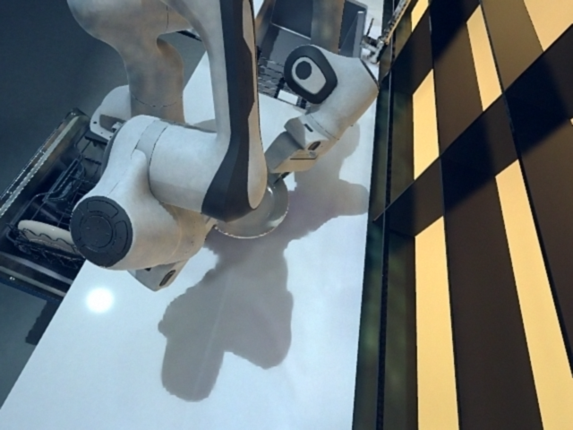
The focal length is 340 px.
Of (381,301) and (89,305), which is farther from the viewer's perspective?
(381,301)

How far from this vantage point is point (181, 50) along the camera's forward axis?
2.264 meters

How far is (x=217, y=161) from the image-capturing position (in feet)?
1.138

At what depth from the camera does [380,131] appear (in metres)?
1.068

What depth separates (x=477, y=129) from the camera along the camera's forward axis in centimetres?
58.8

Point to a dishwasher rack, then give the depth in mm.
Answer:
(65,192), 1019 mm

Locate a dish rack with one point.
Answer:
(280,82)

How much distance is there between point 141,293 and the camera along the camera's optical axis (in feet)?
2.105

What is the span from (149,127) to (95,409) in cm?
46.2

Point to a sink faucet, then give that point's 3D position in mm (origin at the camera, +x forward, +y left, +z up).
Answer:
(376, 46), at (1196, -316, 593)

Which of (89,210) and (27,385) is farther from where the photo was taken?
(27,385)

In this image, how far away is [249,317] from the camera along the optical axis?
67.3 centimetres

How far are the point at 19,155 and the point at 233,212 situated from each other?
1.743 meters

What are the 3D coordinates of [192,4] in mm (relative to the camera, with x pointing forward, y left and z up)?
(285, 78, 176)

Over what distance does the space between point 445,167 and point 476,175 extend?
69 millimetres

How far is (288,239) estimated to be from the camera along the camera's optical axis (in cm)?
78.5

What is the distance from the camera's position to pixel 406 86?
1191mm

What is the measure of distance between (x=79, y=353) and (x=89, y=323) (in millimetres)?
48

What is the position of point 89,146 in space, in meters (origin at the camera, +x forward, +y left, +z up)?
(1.157, 0.671, 0.233)

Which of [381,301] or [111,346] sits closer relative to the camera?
[111,346]
